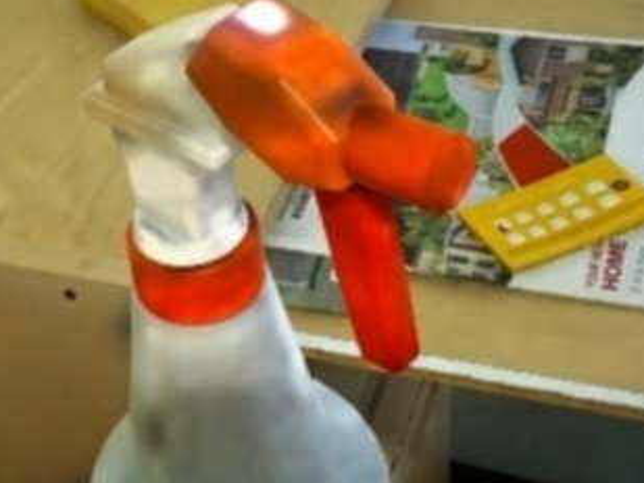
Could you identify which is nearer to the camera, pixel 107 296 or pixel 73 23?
pixel 107 296

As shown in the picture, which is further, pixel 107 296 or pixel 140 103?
pixel 107 296

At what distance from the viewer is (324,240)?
69.0cm

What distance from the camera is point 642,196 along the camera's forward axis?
0.700 m

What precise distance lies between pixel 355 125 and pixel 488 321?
41.4 centimetres

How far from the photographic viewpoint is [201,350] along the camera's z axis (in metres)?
0.323

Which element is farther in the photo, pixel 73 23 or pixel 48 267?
pixel 73 23

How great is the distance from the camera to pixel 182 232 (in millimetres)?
309

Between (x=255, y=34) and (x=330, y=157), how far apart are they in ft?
0.089

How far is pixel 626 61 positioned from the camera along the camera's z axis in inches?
31.52

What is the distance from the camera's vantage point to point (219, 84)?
0.259 meters

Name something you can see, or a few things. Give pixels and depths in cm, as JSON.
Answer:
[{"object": "yellow rectangular packet", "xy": [517, 232], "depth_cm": 68.7}, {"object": "white spray bottle", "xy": [192, 477], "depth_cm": 34.7}]

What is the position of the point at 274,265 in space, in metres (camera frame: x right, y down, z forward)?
(-0.023, 0.012, 0.683)

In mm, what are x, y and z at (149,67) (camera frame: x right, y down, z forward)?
(-35, -35, 279)

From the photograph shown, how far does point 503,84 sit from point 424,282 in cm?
16.6

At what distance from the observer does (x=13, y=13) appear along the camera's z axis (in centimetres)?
82.0

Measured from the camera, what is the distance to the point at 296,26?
0.841ft

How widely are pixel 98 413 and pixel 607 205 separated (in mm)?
271
